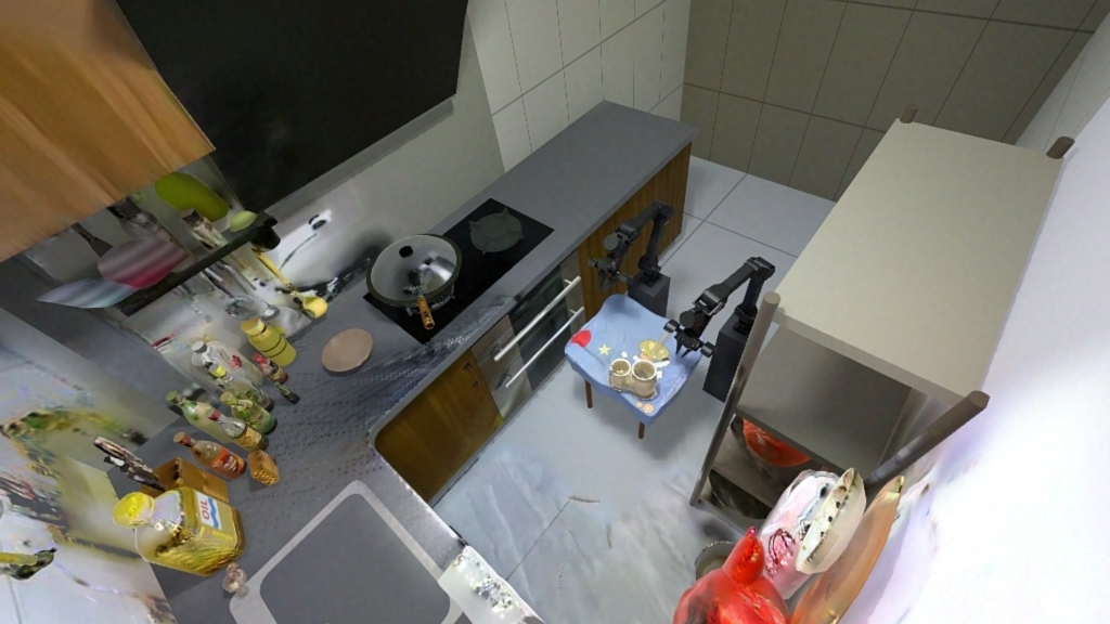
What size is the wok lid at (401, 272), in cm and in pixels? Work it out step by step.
Physical span: about 31.8 cm
Edge pixels: (373, 286), (452, 247)
Span in the image = sqrt((452 - 373)^2 + (286 - 247)^2) = 88 px
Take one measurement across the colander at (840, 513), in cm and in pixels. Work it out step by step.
Physical span: about 18.3 cm
Edge pixels: (806, 574), (861, 477)
Span in the image = sqrt((861 - 806)^2 + (574 - 477)^2) = 112 px
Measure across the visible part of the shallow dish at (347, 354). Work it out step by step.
Physical span: about 18.2 cm
Edge pixels: (323, 362), (371, 338)
Span in the image = sqrt((371 - 323)^2 + (362 - 338)^2) = 54 px
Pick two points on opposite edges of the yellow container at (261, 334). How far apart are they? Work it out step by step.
Physical span: about 21.2 cm
Edge pixels: (247, 320), (289, 362)
Span in the image = sqrt((289 - 247)^2 + (362 - 320)^2) = 59 px
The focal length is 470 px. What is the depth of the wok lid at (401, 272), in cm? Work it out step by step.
Distance from the camera = focal length * physical span / span in the image = 470 * 31.8 / 88 = 169.8 cm
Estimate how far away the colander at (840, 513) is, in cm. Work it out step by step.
Distance from the camera = focal length * physical span / span in the image = 470 * 18.3 / 112 = 76.8 cm
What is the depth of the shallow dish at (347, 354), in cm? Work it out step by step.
Distance from the camera = focal length * physical span / span in the image = 470 * 18.2 / 54 = 158.4 cm
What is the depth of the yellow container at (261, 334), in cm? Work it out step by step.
Distance from the camera = focal length * physical span / span in the image = 470 * 21.2 / 59 = 168.9 cm
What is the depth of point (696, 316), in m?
1.511
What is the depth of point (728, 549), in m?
1.687
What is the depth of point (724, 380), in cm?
217.1
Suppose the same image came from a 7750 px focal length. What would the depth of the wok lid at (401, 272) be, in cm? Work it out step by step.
Distance from the camera = focal length * physical span / span in the image = 7750 * 31.8 / 88 = 2800.6 cm
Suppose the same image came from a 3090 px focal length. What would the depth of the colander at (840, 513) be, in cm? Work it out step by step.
Distance from the camera = focal length * physical span / span in the image = 3090 * 18.3 / 112 = 504.9 cm
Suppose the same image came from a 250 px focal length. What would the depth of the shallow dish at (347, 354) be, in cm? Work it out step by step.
Distance from the camera = focal length * physical span / span in the image = 250 * 18.2 / 54 = 84.3 cm
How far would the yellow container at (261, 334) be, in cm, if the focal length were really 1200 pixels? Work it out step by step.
Distance from the camera = focal length * physical span / span in the image = 1200 * 21.2 / 59 = 431.2 cm
